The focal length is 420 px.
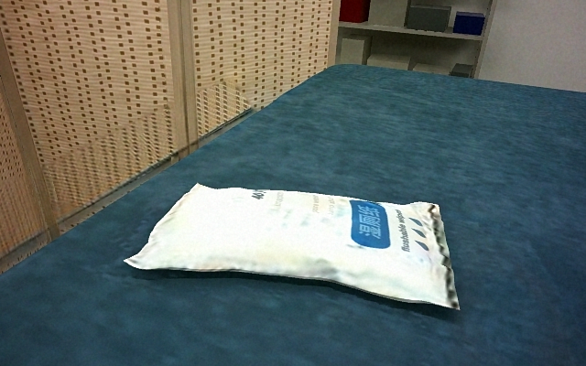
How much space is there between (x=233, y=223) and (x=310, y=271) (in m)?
0.060

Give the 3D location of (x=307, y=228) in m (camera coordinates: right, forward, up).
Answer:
(0.009, 0.272, -0.029)

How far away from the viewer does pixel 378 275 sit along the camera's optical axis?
24.3 cm

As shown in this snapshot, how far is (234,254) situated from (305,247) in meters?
0.043

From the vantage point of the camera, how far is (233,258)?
0.838ft

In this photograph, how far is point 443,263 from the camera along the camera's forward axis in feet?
0.862

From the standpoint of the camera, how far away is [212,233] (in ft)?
0.871

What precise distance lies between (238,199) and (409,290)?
0.133 m

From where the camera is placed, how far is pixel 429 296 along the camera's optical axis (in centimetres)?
23.6

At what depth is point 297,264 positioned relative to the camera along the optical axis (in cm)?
25.2

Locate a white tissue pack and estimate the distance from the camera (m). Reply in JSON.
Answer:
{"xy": [264, 224], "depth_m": 0.273}

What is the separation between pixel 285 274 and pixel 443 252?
0.343 ft

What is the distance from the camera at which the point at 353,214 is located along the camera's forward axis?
290 mm

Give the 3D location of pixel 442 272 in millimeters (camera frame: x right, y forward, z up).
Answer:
(89, 253, -53)

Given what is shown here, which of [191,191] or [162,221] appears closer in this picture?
[162,221]

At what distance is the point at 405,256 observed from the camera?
0.831 feet

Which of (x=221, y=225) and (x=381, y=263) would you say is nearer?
(x=381, y=263)

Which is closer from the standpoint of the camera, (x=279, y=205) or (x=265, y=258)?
(x=265, y=258)
